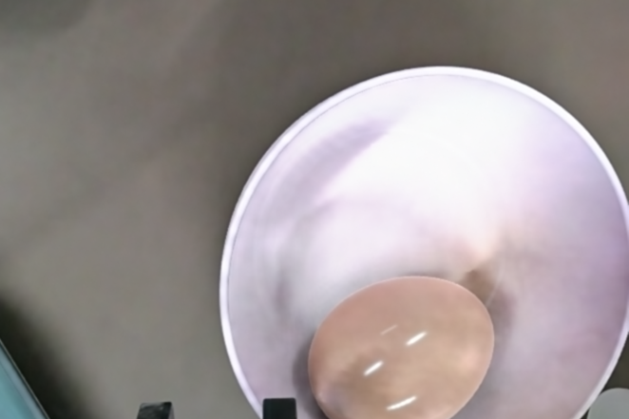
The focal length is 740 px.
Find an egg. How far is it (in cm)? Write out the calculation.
Position in the image: (375, 365)
Endpoints: (344, 298), (457, 412)
Span in the image = sqrt((457 - 344)^2 + (412 - 298)^2) = 161 px
Actual span: about 4.3 cm
Depth = focal length * actual span / span in the image = 740 * 4.3 / 161 = 19.8 cm
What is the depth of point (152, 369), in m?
0.237
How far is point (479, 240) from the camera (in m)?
0.244
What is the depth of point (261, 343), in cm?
22.1
